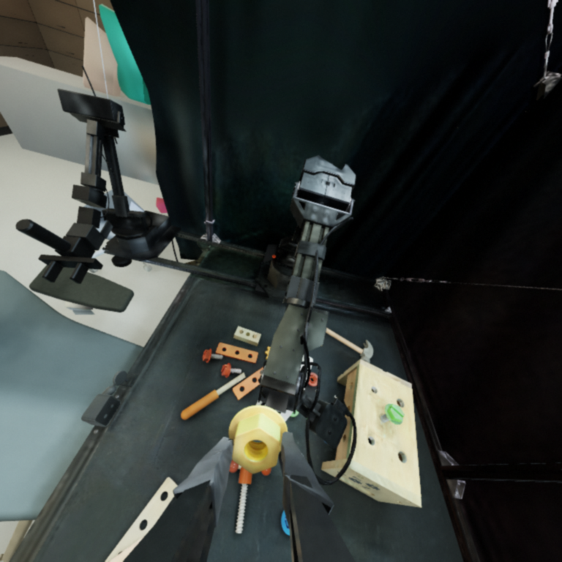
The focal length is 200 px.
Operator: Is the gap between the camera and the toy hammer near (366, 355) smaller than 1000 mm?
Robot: yes
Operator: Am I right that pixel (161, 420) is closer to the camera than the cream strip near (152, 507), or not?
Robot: no
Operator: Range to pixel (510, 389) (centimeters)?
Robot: about 39.9 cm
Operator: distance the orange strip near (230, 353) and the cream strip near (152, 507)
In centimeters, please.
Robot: about 28.6 cm
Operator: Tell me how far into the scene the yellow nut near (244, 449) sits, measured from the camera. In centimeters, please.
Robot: about 11.0 cm
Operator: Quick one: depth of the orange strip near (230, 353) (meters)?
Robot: about 0.544 m
